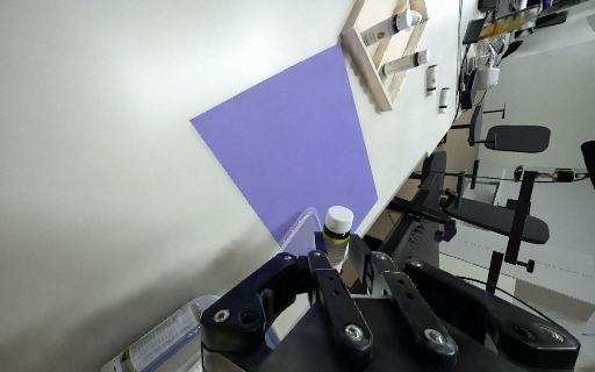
Question: Say how far the tool tip is from the purple mat seen at (x=282, y=155). Use a full sentence.
Answer: Right now, the purple mat seen at (x=282, y=155) is 5.6 inches from the gripper tips.

Question: Say how far the tool tip is from the grey banded bottle seen at (x=384, y=26). Use a full sentence.
Answer: Right now, the grey banded bottle seen at (x=384, y=26) is 12.9 inches from the gripper tips.

